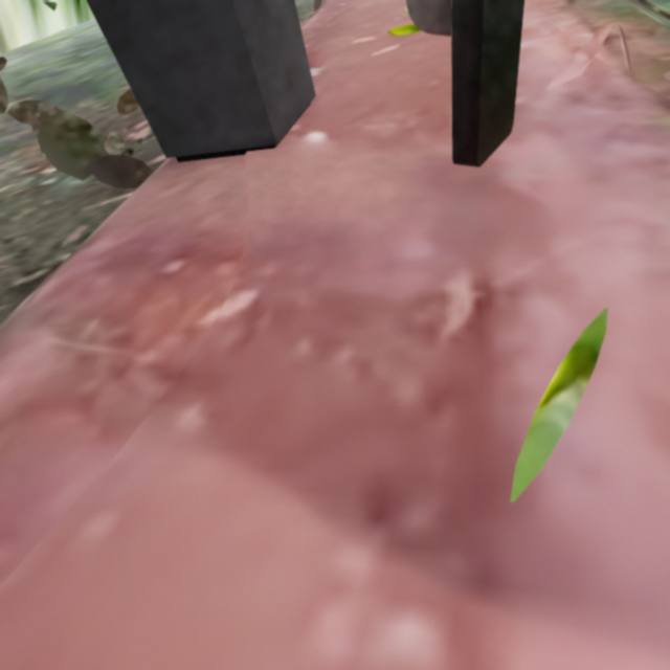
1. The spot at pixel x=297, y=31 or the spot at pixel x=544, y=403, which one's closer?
the spot at pixel x=544, y=403
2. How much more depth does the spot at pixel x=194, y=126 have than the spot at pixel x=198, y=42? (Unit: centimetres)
5.6 cm
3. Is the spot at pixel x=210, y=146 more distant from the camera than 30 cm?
yes
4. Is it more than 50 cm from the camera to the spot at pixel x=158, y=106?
no
